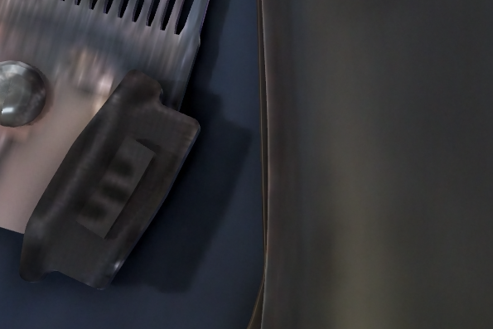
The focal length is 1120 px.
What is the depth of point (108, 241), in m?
0.134
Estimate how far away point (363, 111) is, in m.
0.099
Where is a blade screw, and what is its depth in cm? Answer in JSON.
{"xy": [1, 90], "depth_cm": 13.8}
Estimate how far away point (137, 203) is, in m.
0.135
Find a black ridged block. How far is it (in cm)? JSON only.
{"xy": [128, 140], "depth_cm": 13.4}
